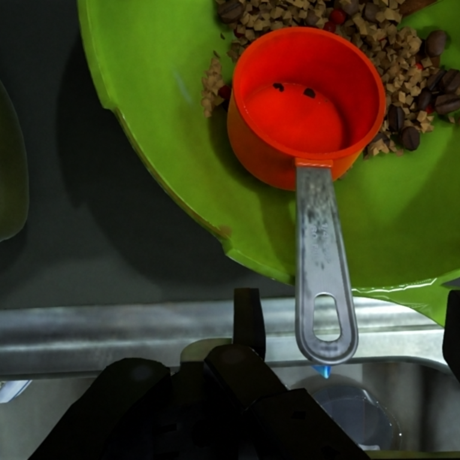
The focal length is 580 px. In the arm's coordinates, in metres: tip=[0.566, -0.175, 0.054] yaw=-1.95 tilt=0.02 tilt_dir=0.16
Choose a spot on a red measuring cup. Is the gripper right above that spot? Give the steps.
Red measuring cup: pixel (283, 132)
Where the gripper would land: (337, 286)
Offset right in the picture: about -0.015 m
Offset up in the picture: about 0.043 m
Picture right, in the arm's axes = (cos(yaw), sin(yaw)) = (cos(-1.95), sin(-1.95)) = (-0.370, -0.929)
Picture up, in the arm's axes = (-sin(yaw), cos(yaw)) = (0.929, -0.370)
Move = offset right * picture right + offset up * picture up = -0.015 * (-0.370, -0.929) + 0.043 * (0.929, -0.370) = (0.045, -0.002) m
New position = tip + move = (0.566, -0.175) + (0.045, -0.002) = (0.611, -0.177) m
Length of the move = sqrt(0.045^2 + (-0.002)^2) = 0.045 m
Lined up (within 0.02 m)? 0.045 >= 0.02, so no
